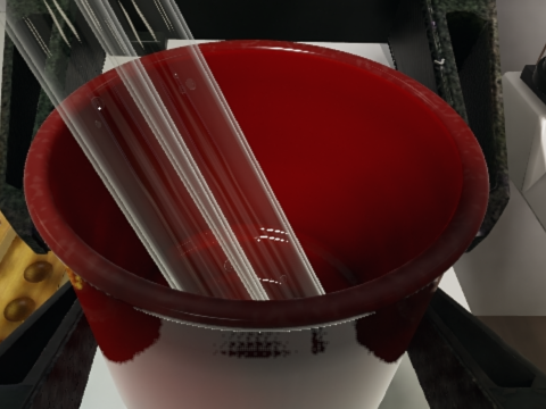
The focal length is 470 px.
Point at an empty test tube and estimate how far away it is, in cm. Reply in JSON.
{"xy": [77, 57], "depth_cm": 7.6}
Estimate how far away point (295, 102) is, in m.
0.122
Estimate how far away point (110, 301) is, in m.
0.068
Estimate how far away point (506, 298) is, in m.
1.126
